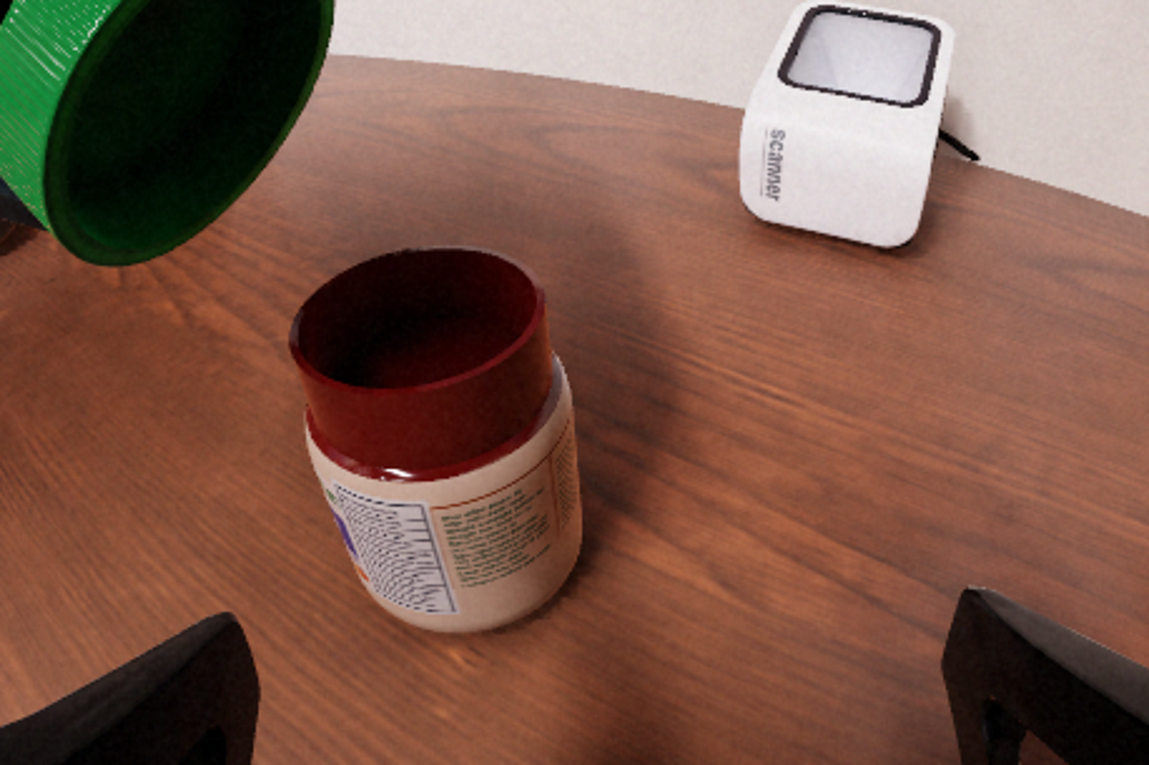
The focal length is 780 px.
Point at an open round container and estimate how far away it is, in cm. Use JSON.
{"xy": [475, 430], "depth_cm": 16.0}
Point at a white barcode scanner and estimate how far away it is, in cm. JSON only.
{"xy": [831, 109], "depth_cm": 32.7}
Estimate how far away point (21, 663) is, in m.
0.185
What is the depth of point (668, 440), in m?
0.257
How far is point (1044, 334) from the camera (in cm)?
29.4
